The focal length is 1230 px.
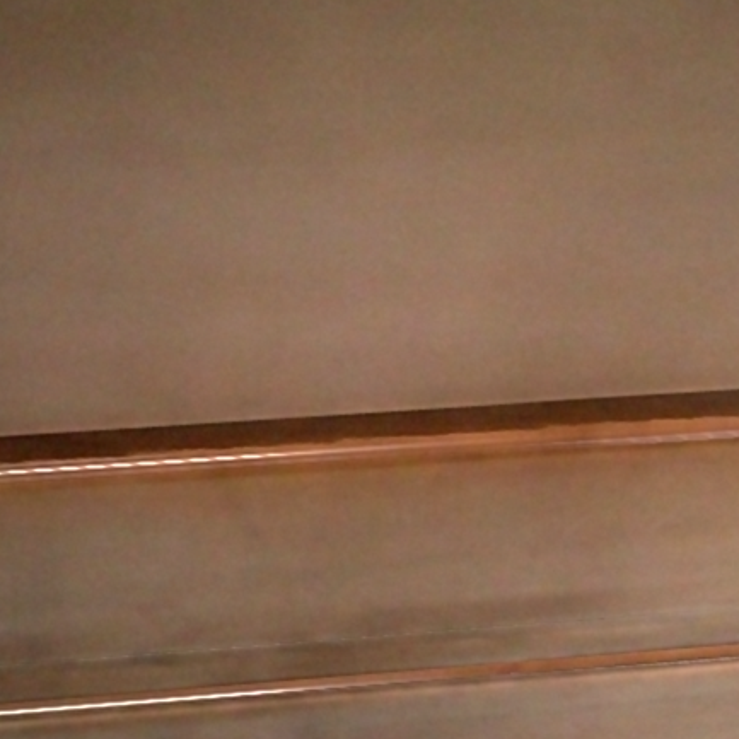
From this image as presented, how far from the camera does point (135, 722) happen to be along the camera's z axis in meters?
0.13

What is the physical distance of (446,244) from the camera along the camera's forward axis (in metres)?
0.08

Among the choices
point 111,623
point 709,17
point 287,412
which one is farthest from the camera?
point 111,623

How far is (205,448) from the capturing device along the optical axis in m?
0.09

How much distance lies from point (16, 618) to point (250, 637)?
0.071 ft

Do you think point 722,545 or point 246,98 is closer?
point 246,98

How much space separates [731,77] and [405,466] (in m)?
0.04

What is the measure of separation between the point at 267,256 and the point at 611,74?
2.3 centimetres

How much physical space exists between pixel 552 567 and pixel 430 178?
4.9 cm

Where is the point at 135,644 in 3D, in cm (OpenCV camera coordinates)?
(-2.2, 2.6, 11.3)

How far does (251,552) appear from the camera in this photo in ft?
0.34

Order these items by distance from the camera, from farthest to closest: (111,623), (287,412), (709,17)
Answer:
(111,623) > (287,412) > (709,17)

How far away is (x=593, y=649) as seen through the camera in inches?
5.07

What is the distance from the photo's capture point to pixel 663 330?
8.7 cm

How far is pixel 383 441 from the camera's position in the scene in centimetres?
9.5

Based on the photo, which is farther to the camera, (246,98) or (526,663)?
(526,663)

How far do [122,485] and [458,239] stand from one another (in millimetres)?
34

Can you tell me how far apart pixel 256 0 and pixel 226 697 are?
0.08 metres

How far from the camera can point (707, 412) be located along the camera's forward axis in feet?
0.32

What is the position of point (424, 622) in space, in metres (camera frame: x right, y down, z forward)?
(0.005, 0.024, 0.116)

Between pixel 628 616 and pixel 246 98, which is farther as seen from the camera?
pixel 628 616

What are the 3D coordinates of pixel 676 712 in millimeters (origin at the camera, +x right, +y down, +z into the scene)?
(35, 39, 140)

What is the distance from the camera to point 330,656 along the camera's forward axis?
4.88 inches
